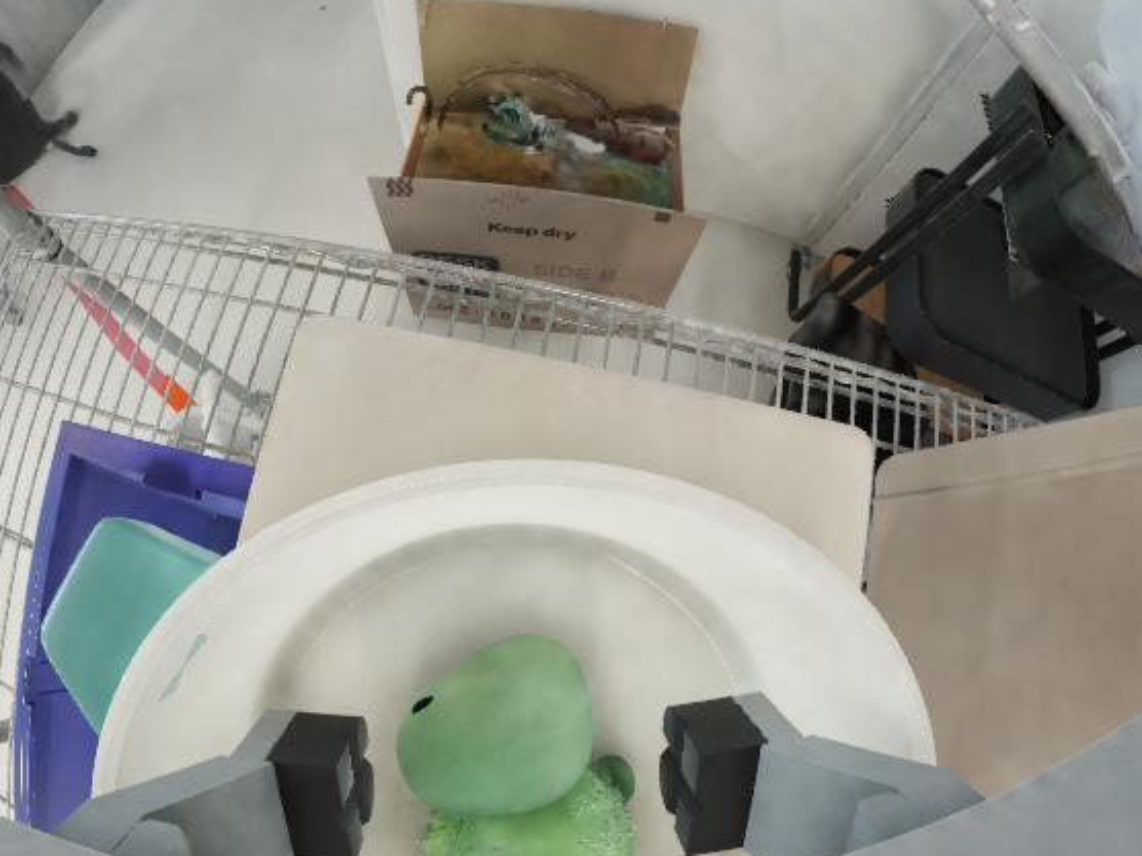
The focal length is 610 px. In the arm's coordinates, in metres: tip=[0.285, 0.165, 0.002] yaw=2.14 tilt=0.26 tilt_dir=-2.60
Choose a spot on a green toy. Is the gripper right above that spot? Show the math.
Green toy: pixel (553, 822)
Where the gripper would land: (514, 733)
Gap right in the image: about 0.006 m
Gap up in the image: about -0.020 m
Image right, in the arm's axes = (cos(yaw), sin(yaw)) = (cos(2.14), sin(2.14)) = (-0.539, 0.842)
Image up, in the arm's axes = (-sin(yaw), cos(yaw)) = (-0.842, -0.539)
Move = gap right * image right + gap up * image up = 0.006 * (-0.539, 0.842) + (-0.020) * (-0.842, -0.539) = (0.014, 0.016) m
Target = tip + move = (0.285, 0.165) + (0.014, 0.016) = (0.299, 0.181) m
Length of the move = sqrt(0.014^2 + 0.016^2) = 0.021 m
Lined up (within 0.02 m)? 0.021 >= 0.02, so no
